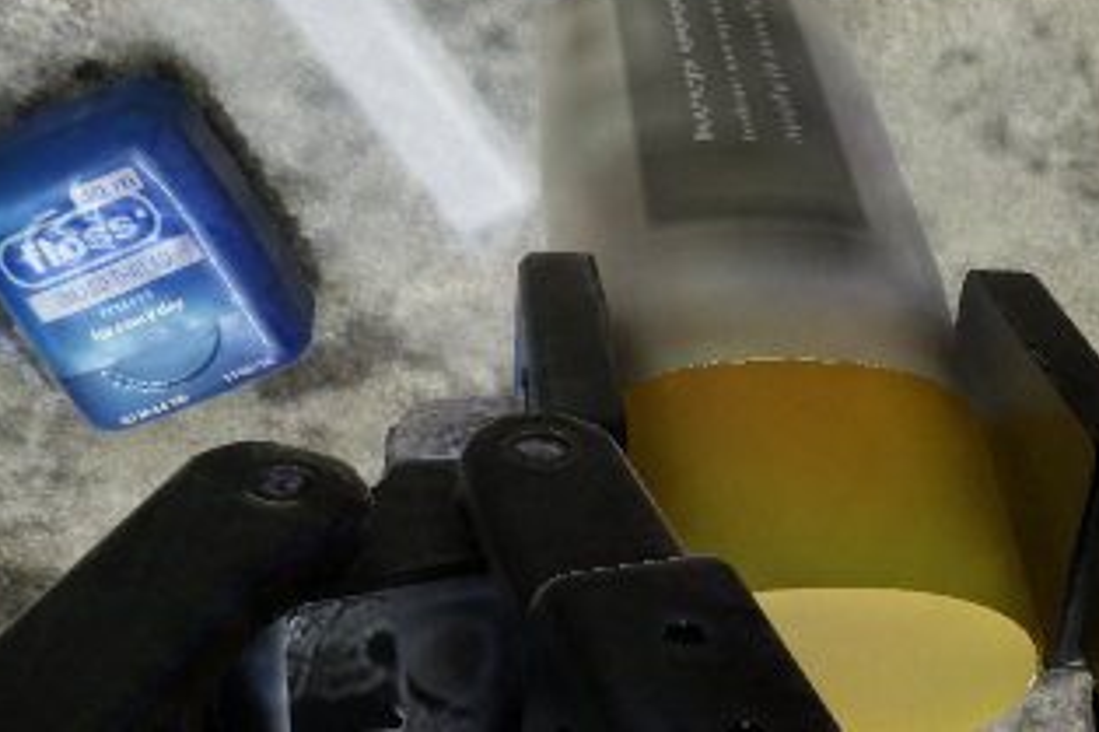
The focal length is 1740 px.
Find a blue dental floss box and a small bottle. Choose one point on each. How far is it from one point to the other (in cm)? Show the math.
Blue dental floss box: pixel (92, 278), depth ≈ 26.6 cm
Small bottle: pixel (691, 89), depth ≈ 20.0 cm
Gap across the image ≈ 8.8 cm
Depth gap = 26.6 - 20.0 = 6.6 cm
Straight-line distance = √(gap across the image² + depth gap²) = √(8.8² + 6.6²) = 11.0 cm
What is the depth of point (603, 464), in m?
0.122
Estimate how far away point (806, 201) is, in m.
0.181
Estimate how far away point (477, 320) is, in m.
0.296
